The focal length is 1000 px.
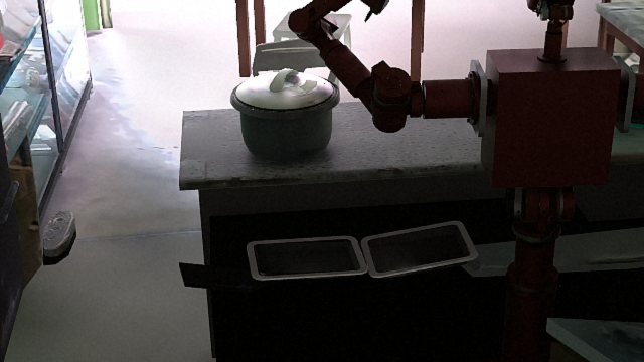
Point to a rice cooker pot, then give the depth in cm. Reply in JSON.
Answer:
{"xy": [299, 128], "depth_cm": 274.3}

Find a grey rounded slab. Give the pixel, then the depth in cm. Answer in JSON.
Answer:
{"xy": [54, 229], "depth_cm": 310.4}

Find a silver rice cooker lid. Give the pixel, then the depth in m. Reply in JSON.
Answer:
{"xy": [261, 91], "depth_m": 2.769}

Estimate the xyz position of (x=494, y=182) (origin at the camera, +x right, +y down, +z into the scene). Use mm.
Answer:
(421, 4, 2443)

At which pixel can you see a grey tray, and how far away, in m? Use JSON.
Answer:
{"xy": [357, 253], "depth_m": 2.976}

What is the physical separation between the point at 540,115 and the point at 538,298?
52.9 cm

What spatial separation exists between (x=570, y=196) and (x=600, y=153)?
15.1 cm

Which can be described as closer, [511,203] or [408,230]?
[511,203]

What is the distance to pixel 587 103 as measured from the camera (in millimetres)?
2357

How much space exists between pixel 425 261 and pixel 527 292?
425 millimetres

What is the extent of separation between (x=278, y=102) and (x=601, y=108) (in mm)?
857

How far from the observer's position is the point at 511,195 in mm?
2539

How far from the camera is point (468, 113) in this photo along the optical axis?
2403 millimetres

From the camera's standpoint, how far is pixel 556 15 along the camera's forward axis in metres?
2.32

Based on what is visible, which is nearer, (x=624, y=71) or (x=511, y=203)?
(x=624, y=71)

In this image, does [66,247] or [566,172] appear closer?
[566,172]

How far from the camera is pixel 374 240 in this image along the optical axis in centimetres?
307.7

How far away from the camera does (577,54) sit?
2.42 metres

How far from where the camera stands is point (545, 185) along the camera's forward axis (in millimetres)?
2451

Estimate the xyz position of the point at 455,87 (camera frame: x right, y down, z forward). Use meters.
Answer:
(0.318, -0.222, 2.389)

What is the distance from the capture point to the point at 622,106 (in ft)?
7.87
